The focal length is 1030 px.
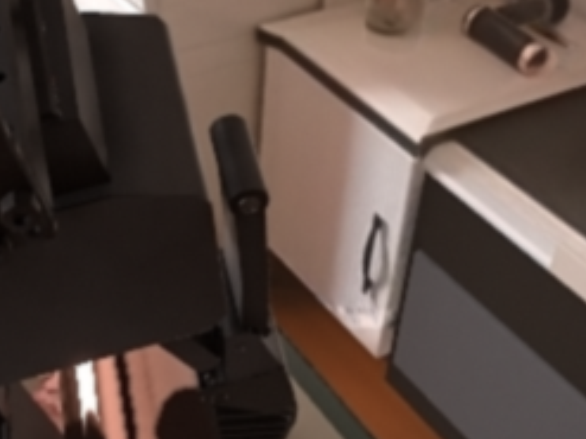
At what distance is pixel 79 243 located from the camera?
18.7 cm

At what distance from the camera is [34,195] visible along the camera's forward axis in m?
0.14

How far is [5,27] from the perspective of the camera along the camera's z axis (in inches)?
6.54

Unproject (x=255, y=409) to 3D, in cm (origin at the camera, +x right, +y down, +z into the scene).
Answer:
(-1.0, 5.0, 27.2)

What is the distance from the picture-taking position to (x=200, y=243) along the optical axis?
19.5 cm

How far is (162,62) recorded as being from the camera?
208 mm

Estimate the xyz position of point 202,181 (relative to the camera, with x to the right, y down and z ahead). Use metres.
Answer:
(-0.017, -0.007, 0.190)

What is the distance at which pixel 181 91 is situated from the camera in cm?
20.6

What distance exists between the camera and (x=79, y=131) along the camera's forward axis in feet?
0.57

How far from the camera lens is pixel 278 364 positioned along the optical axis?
0.847ft

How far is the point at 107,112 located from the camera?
195 millimetres
